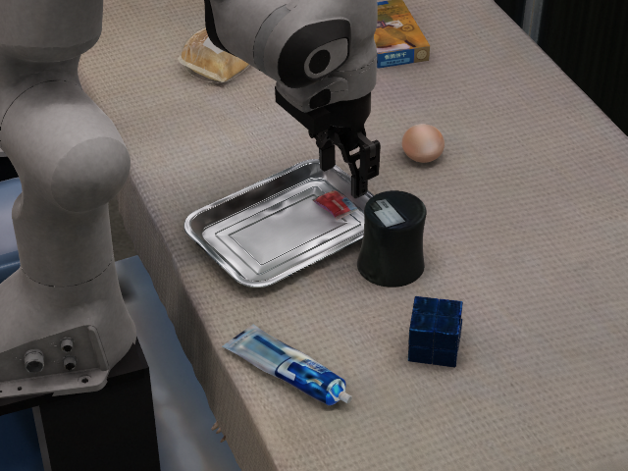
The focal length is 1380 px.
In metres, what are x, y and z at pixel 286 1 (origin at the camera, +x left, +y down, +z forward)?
(0.034, -0.287, 1.690)

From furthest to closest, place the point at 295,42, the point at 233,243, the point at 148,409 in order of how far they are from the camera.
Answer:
1. the point at 233,243
2. the point at 148,409
3. the point at 295,42

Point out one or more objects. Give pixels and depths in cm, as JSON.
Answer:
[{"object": "black container", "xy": [391, 250], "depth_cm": 178.4}, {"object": "dark blue cube", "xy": [440, 347], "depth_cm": 168.9}, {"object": "small red packet", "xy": [338, 207], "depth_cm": 192.1}]

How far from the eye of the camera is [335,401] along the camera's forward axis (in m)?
1.65

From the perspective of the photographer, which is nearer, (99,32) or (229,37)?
(99,32)

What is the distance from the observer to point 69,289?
1605 mm

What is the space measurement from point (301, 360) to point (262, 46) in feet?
1.26

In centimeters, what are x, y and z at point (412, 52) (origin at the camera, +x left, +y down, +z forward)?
(-15.8, -29.3, 220.4)

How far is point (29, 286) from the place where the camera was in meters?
1.62

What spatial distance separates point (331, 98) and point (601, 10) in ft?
3.49

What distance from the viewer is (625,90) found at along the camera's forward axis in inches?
103.52

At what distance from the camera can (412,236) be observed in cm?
177.6

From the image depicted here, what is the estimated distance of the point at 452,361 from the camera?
1698 mm

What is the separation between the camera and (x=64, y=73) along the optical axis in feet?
4.93

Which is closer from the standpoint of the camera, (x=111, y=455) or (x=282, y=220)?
(x=111, y=455)

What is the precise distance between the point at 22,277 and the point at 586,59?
1.48m

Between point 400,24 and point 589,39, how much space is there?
24.27 inches

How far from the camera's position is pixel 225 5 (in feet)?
5.58
